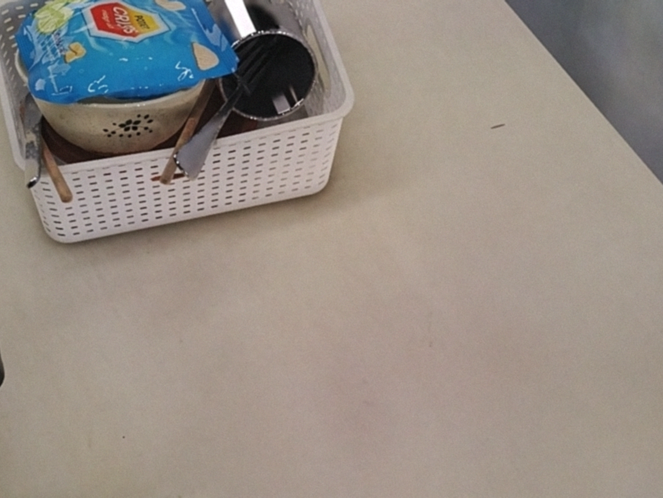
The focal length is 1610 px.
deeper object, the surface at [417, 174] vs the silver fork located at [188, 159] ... the surface at [417, 174]
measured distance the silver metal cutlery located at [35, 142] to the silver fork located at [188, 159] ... 0.104 m
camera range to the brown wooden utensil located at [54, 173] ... 0.933 m
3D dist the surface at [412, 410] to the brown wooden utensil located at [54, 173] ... 0.262 m
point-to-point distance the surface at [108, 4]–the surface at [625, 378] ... 0.405 m
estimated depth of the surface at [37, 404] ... 0.986 m
